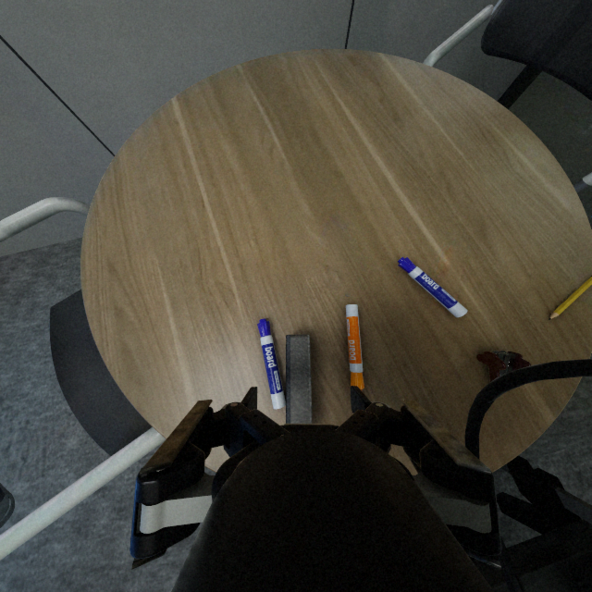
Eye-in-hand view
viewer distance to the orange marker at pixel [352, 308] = 10.9 inches
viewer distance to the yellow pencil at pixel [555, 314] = 11.2 inches
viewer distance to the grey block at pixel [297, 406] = 8.4 inches
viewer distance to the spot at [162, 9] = 20.7 inches
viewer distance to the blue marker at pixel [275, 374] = 10.0 inches
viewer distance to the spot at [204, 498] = 2.9 inches
